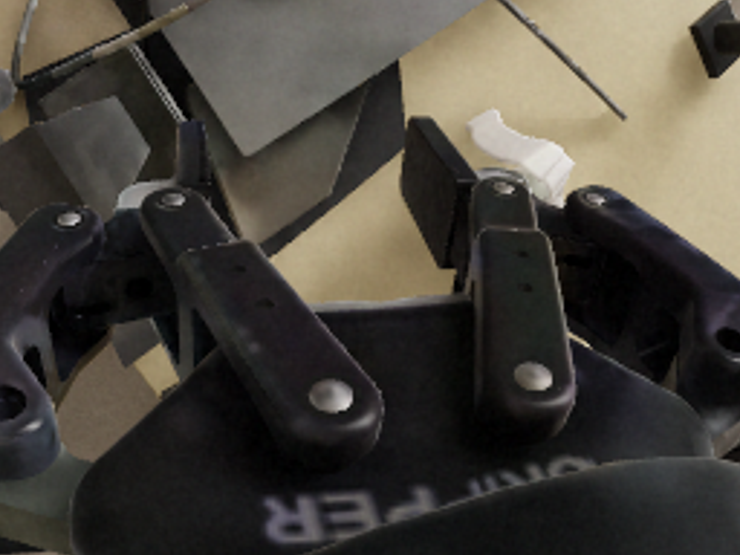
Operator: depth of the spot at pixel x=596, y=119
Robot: The depth is 60.6 centimetres.
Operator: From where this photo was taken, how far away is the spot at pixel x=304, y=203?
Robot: Roughly 53.3 centimetres.
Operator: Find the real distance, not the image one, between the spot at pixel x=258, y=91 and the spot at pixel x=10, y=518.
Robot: About 44.5 centimetres apart.
